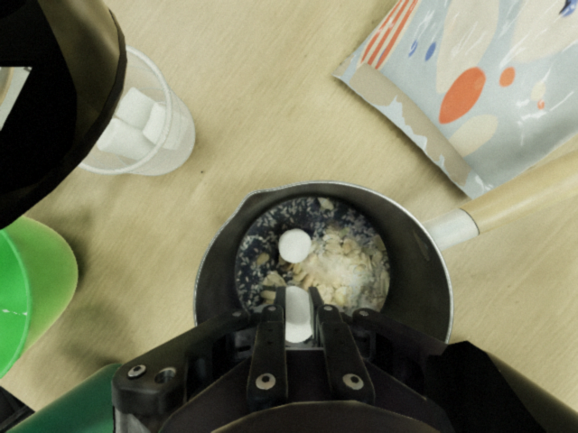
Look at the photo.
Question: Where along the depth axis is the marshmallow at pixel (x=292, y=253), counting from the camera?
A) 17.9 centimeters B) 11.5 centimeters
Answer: A

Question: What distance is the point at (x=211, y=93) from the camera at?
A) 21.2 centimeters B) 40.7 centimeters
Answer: A

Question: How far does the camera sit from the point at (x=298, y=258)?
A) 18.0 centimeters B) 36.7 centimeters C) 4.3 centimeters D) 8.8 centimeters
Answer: A

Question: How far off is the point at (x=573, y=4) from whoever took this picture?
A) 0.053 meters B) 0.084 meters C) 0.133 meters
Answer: C

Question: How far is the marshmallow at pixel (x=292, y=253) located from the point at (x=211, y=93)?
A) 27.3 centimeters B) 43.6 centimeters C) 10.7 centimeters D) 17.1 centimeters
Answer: D

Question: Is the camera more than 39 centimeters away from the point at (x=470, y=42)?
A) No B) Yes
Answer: A

